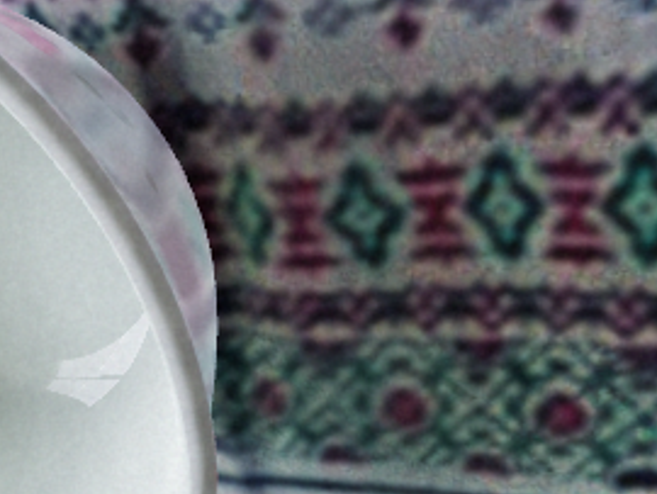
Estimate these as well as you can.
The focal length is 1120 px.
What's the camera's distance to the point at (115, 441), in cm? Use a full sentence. The point at (115, 441) appears at a camera distance of 16.6 centimeters.
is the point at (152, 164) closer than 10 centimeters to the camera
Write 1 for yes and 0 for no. 0
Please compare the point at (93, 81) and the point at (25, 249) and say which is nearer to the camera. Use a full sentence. Of the point at (93, 81) and the point at (25, 249), the shallower in depth is the point at (93, 81).
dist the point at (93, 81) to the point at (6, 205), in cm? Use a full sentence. A string stretched from the point at (93, 81) to the point at (6, 205) would measure 4.5 centimeters.
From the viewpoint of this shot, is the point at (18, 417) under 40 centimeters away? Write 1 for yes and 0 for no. 1
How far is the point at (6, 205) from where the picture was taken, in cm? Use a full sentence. The distance between the lens and the point at (6, 205) is 16.7 centimeters.
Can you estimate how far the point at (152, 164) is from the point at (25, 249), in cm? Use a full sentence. A string stretched from the point at (25, 249) to the point at (152, 164) would measure 5.0 centimeters.
